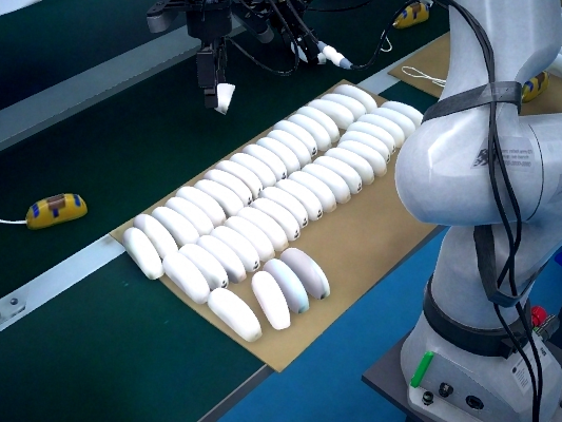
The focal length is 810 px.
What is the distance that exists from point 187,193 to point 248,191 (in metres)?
0.098

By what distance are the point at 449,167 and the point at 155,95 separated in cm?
88.6

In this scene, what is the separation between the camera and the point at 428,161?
2.589 ft

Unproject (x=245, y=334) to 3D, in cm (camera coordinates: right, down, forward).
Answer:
(-4.8, 16.7, 108.9)

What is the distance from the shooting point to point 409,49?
1.730 meters

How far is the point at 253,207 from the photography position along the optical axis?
1263 millimetres

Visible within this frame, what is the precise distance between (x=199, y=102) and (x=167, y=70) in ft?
0.435

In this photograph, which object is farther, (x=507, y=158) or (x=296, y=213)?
(x=296, y=213)

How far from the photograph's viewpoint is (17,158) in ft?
4.553

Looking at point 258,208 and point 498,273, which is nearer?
point 498,273

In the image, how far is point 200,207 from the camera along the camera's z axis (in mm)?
1249

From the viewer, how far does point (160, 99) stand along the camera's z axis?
154.2 cm

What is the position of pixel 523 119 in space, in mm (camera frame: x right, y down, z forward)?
(245, -92, 822)

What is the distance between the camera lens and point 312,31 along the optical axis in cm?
155.2

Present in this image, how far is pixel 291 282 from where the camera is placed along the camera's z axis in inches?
44.44

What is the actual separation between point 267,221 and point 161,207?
0.537 feet

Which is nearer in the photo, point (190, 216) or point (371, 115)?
point (190, 216)
